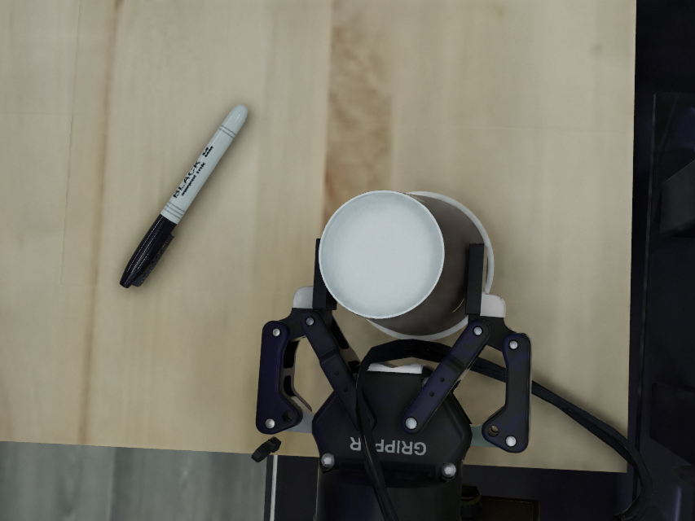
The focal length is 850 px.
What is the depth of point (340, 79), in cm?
54.4
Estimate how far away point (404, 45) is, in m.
0.543
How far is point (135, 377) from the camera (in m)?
0.536
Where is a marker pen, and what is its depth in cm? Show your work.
Location: (197, 177)
Edge pixels: (168, 218), (244, 105)
Span in pixels = √((244 - 168)² + (218 - 105)²) = 136 px
True span ≈ 8.5 cm
Depth = focal length · true span / span in pixels = 850 · 8.5 / 136 = 53.1 cm
